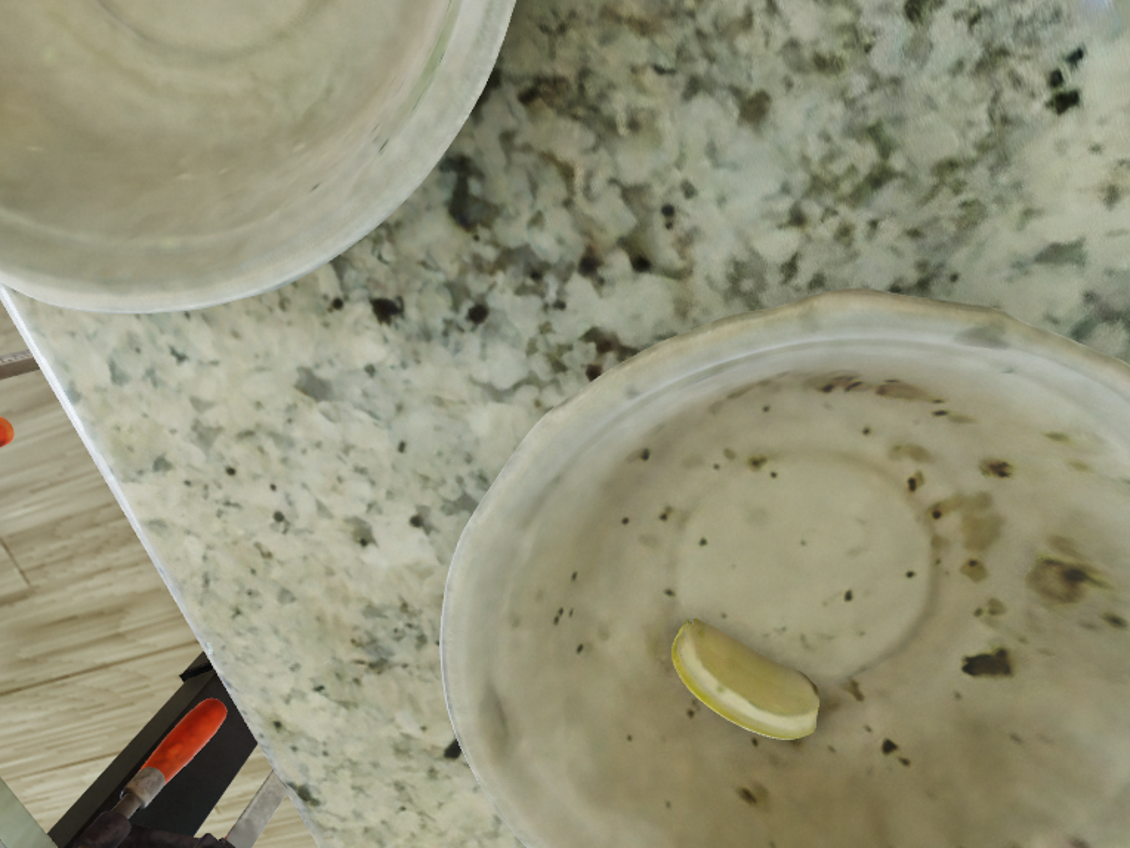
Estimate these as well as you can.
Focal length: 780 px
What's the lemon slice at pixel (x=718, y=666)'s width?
2.5 centimeters
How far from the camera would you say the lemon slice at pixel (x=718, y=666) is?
25.5 centimeters
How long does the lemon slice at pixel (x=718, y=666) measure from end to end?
5.4 centimeters
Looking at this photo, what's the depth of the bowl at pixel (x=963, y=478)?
23.8 centimeters
